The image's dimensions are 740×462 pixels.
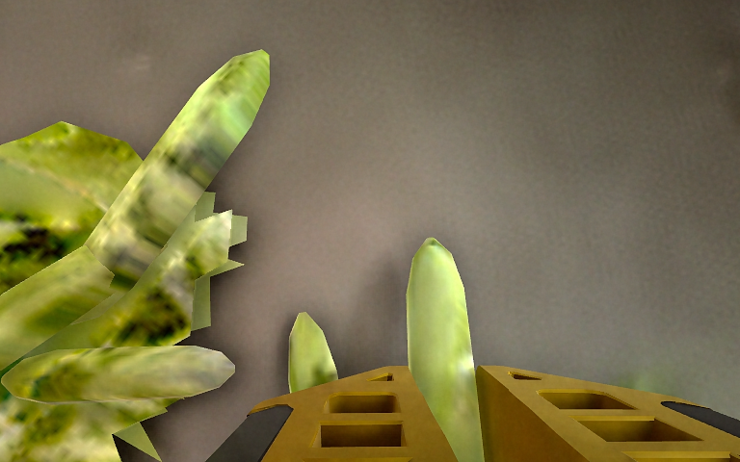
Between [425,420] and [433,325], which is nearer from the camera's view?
[425,420]

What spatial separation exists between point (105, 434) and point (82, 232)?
0.05 m

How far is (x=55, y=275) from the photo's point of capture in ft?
0.28

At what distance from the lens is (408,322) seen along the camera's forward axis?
0.09 m

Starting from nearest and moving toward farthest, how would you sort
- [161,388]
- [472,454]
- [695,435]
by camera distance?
1. [695,435]
2. [472,454]
3. [161,388]

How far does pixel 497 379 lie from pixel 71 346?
0.10m

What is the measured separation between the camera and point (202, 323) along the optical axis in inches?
4.29

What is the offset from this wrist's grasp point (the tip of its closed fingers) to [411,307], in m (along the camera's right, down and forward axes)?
(-0.006, -0.016, 0.004)

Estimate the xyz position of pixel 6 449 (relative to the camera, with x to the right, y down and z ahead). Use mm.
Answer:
(-86, 52, 93)

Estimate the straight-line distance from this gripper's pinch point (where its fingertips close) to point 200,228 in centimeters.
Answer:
7.1

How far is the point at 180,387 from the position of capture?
96 mm

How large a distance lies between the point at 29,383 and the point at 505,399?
0.337ft

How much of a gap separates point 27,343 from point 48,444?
30 mm

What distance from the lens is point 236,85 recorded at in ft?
0.30

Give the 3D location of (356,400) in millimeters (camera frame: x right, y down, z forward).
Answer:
(-2, 28, 64)

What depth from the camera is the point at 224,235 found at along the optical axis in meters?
0.10

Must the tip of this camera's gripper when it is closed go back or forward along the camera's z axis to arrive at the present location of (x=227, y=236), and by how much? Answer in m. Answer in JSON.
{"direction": "forward", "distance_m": 0.018}

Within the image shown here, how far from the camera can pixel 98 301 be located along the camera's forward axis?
0.299 ft

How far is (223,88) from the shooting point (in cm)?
9.0

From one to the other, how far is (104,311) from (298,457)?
79 mm

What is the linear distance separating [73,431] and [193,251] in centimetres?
5.1

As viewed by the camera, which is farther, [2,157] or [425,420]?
[2,157]

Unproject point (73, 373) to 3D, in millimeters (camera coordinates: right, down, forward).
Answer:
(-69, 33, 91)

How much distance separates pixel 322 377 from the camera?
3.95 inches

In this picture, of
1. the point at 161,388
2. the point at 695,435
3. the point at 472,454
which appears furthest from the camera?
the point at 161,388

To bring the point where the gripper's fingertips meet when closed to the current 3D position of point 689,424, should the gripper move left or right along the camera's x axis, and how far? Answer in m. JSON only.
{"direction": "right", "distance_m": 0.024}

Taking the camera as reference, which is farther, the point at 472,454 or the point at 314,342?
the point at 314,342
